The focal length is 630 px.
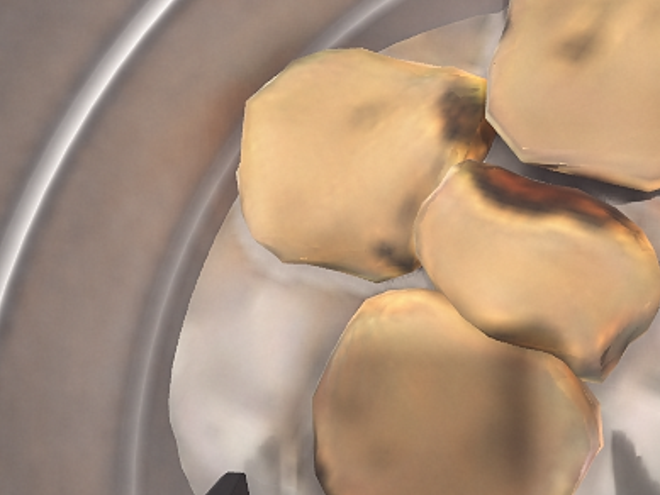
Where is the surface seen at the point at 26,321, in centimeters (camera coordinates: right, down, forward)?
(-5.8, 1.4, 13.1)

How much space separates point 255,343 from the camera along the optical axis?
0.146 metres

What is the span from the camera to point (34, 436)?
13.1 cm

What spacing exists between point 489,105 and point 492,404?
6.1 centimetres

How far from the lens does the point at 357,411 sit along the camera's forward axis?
12.5 centimetres

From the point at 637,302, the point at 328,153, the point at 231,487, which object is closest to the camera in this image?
the point at 231,487

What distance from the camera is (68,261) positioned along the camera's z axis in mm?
136

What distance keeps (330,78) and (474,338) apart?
0.068m

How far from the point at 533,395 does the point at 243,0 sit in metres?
0.104

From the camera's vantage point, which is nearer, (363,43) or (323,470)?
(323,470)

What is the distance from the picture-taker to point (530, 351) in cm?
12.0

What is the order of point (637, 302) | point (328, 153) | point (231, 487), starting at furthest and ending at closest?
point (328, 153)
point (637, 302)
point (231, 487)

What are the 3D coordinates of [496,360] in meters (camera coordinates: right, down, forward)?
(0.033, 0.022, 0.121)

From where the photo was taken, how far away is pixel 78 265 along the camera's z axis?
0.138 metres

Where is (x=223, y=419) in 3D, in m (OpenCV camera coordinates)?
(-0.023, 0.038, 0.145)

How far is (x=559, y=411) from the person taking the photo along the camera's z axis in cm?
12.0

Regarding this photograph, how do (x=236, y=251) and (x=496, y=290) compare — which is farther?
(x=236, y=251)

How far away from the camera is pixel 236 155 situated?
0.511 feet

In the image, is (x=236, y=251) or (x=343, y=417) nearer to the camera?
(x=343, y=417)

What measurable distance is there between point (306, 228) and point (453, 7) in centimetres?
7.0

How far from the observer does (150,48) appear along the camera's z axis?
5.38 inches

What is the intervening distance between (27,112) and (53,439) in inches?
2.51

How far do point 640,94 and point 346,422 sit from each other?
0.293 feet
